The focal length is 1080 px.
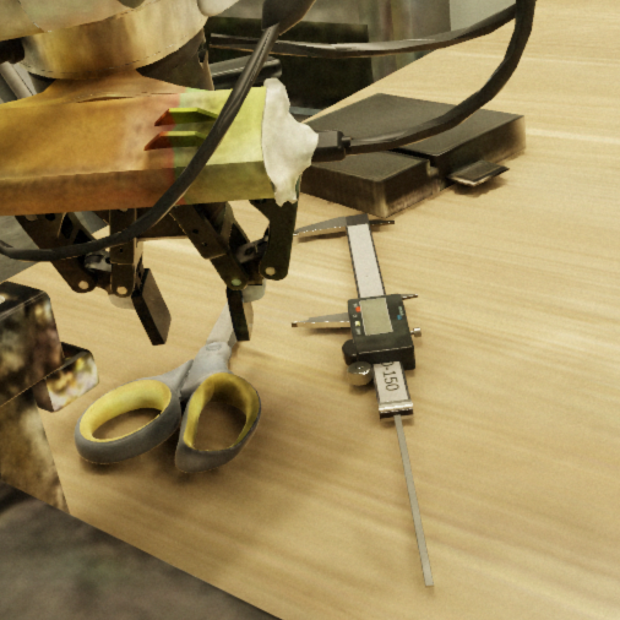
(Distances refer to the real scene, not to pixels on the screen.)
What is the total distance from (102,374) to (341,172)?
0.791ft

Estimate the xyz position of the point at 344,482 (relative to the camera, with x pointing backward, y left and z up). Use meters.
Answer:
(-0.480, -0.015, -0.076)

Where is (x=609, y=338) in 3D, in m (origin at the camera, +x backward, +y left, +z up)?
(-0.557, -0.152, -0.015)

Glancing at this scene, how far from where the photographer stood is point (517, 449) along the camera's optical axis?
1.593 feet

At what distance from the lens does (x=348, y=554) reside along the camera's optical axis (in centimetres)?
43.8

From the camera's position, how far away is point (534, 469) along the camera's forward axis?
1.545 ft

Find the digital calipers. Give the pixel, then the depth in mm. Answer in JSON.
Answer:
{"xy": [375, 341], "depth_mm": 556}

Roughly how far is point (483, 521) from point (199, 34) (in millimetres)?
231

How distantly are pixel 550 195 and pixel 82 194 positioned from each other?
41.9 cm

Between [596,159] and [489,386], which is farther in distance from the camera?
[596,159]

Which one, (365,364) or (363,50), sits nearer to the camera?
(363,50)

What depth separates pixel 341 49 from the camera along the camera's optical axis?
437 millimetres

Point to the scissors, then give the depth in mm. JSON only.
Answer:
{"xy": [204, 379], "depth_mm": 542}

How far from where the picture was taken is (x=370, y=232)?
69.4 centimetres

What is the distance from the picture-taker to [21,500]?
0.914 feet

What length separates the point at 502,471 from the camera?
1.552 ft

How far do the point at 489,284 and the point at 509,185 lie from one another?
0.147 m

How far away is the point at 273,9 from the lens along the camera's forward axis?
14.38 inches

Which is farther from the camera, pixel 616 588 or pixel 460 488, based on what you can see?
pixel 460 488
